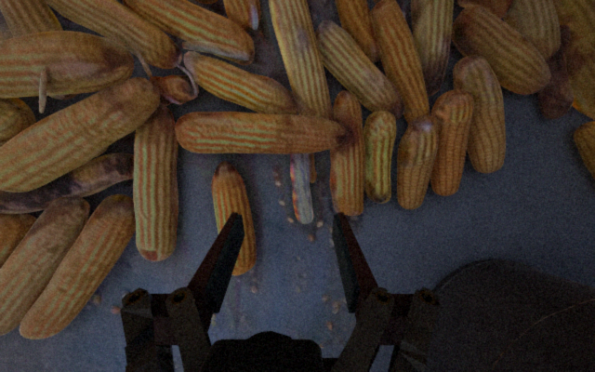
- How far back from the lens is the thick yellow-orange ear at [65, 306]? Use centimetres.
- 25.3 cm
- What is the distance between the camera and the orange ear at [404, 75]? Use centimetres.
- 28.4 cm
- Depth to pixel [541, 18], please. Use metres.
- 0.288 m
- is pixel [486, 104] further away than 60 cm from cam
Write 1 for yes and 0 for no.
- 0
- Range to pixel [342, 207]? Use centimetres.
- 28.1 cm
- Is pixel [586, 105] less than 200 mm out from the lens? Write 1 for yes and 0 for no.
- 0
